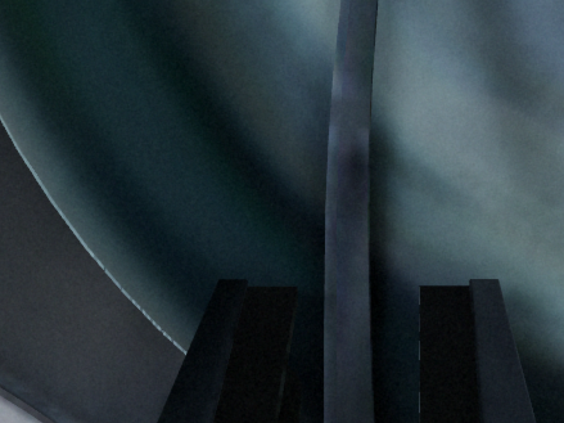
Q1. At what distance from the camera does the point at (253,400) appear (centimetres)?
A1. 15.7

Q2. Pick the nearer of the point at (307,66) and the point at (451,315).
A2. point at (451,315)

Q3. I'd like to know which is nearer the camera: the point at (184,115) or the point at (195,340).
A3. point at (195,340)

